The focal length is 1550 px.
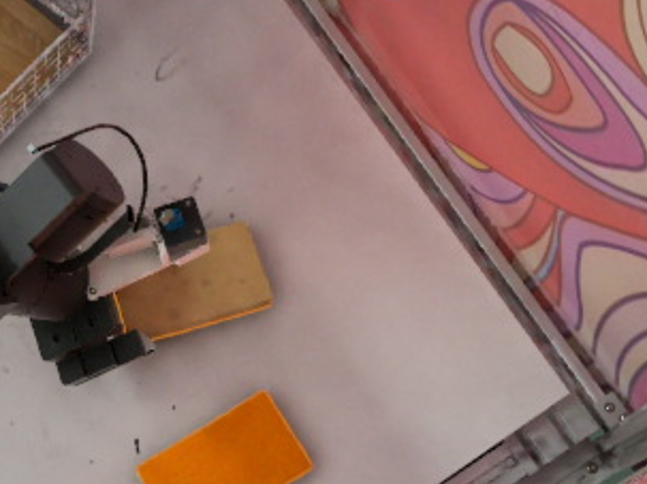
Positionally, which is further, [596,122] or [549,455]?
[549,455]

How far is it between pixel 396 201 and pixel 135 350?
26.7 centimetres

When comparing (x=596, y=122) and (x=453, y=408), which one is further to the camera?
(x=453, y=408)

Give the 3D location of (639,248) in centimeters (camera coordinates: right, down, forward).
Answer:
(21.8, 0.5, 109.4)

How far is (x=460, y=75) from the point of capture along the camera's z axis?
1.189m

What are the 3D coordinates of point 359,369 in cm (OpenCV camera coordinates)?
(2.7, 9.8, 118.8)

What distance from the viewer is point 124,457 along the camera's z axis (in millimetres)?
1141

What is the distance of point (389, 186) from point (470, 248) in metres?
0.083

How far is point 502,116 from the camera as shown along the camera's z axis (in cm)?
116.5

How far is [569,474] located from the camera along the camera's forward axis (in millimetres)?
1239

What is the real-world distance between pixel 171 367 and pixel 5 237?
249 mm

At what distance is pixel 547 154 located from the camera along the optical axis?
1.137m

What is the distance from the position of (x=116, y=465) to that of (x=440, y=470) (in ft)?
0.798

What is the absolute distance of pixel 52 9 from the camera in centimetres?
123.3

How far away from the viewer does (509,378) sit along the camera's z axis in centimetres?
120.2

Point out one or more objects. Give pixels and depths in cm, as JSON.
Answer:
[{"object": "orange cleaning sponge", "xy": [206, 480], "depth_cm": 112.3}]

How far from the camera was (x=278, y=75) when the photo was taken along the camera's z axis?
49.34 inches
